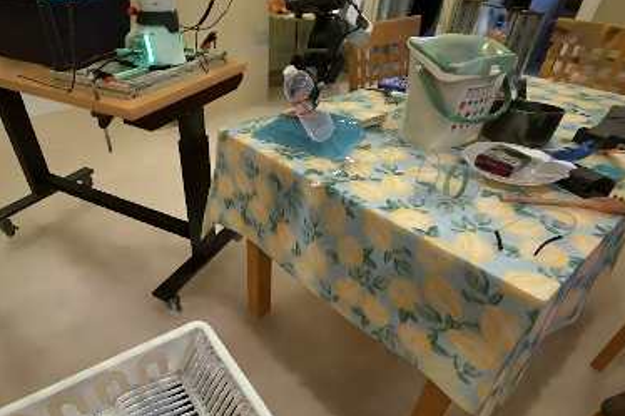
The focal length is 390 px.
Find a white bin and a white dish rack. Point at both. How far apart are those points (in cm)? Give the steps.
White bin: pixel (468, 65), depth: about 86.4 cm
White dish rack: pixel (141, 411), depth: about 72.6 cm
Offset across the image: about 99.5 cm
Depth offset = 86.4 - 72.6 = 13.8 cm
Distance = sqrt(offset across the image^2 + depth offset^2) = sqrt(99.5^2 + 13.8^2) = 100.5 cm
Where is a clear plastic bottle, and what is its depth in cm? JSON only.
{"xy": [315, 117], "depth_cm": 90.1}
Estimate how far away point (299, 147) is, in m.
1.024
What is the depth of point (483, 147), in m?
0.998
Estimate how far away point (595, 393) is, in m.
1.323
